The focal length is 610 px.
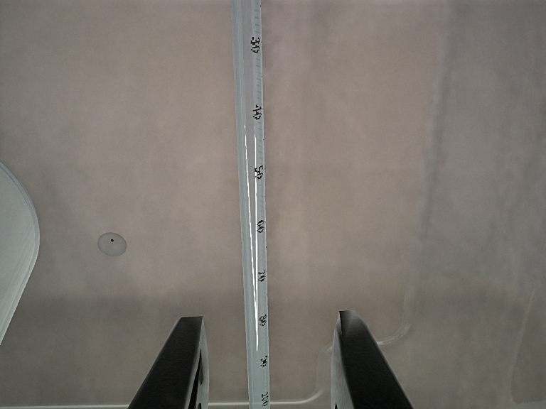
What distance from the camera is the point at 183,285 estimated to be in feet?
0.458

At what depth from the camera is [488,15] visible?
113 millimetres

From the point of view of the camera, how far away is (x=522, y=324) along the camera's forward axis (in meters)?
0.142

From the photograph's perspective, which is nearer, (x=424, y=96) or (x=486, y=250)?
(x=424, y=96)

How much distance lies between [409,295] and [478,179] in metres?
0.032

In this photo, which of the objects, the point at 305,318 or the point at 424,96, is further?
the point at 305,318

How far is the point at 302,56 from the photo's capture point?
0.374 feet

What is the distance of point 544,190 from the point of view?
0.418 feet

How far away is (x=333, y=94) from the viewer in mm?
118

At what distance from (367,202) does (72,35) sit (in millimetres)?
67

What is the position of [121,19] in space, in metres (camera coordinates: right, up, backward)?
(-0.027, 0.033, -0.110)

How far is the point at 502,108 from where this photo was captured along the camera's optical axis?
12.2cm

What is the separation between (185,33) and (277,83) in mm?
19

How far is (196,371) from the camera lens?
0.297ft

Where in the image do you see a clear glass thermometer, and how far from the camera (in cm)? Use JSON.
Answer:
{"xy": [251, 21], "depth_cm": 10.6}

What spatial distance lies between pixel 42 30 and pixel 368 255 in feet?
0.265

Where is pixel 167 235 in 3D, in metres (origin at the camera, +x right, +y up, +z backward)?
(-0.023, -0.007, -0.133)
